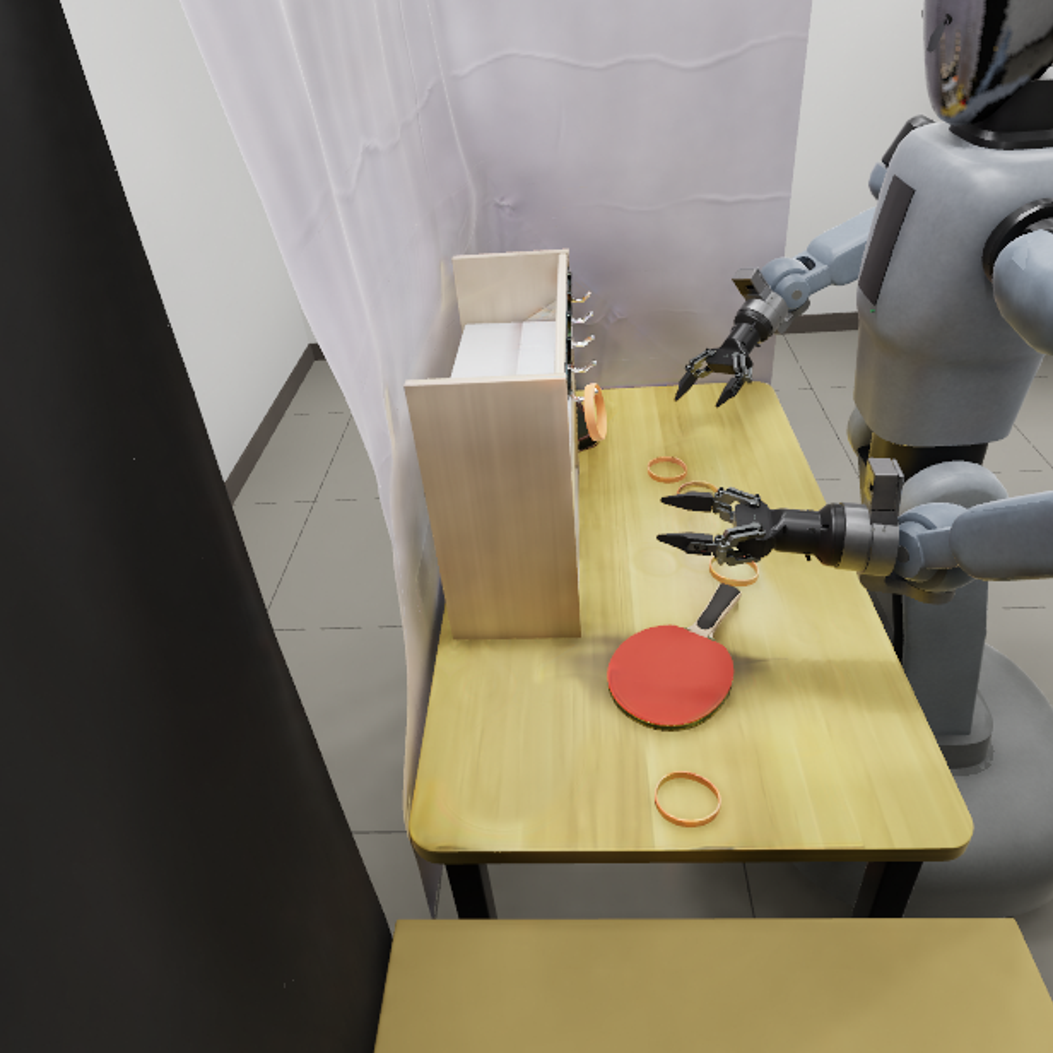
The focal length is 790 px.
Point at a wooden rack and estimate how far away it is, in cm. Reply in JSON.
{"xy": [494, 501], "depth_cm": 95.4}
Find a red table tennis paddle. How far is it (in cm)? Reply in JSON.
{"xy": [667, 693], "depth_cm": 97.8}
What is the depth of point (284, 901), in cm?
54.6
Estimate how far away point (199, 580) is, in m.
0.443
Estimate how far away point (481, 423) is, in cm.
89.0
